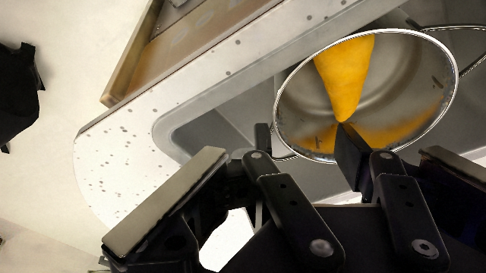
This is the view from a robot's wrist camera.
Where does the surface at <482, 83> lie vertically with respect to the gripper's line of approach, according to the wrist camera? Measure in centimetres. Round it.
1 cm up.
gripper to the surface at <186, 88> move?? left right up down fwd back
1) 7 cm to the right, then 2 cm up, then 4 cm forward
2) 7 cm to the left, then 2 cm up, then 4 cm forward
2
Do you need to move left to be aligned with the surface at <482, 83>?
1) No
2) Yes
1
how far do I still have to push forward to be even with the surface at <116, 133>
1) 5 cm
2) 10 cm
1
I'd like the distance from the camera to the surface at <482, 83>.
1) 24 cm
2) 44 cm
1
left or right to line up w/ the surface at <116, 133>?
1) right
2) left
2
